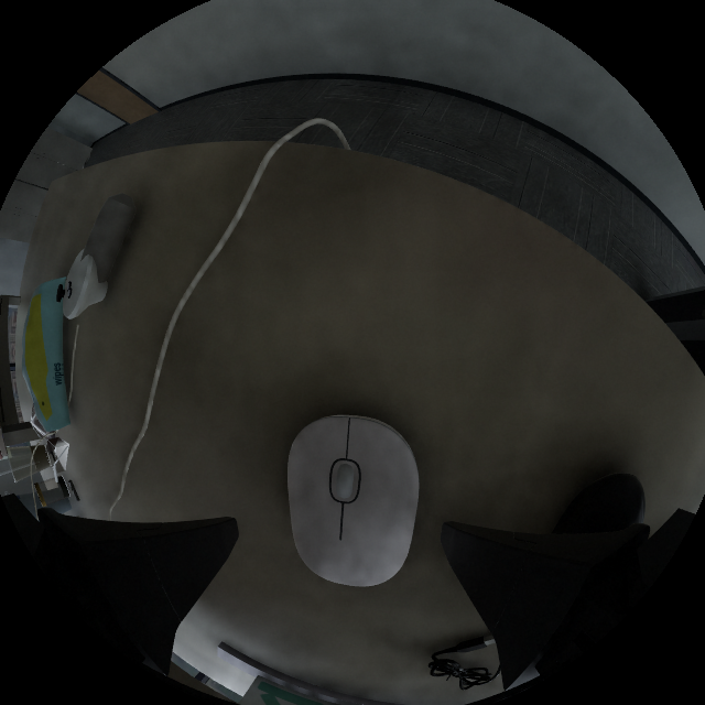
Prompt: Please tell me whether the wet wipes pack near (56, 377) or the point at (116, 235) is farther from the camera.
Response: the wet wipes pack near (56, 377)

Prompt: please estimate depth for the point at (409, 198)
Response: ~4.1 inches

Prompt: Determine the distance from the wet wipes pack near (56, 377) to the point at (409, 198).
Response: ~17.4 inches

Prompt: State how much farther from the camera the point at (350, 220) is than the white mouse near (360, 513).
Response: ~1.0 inches

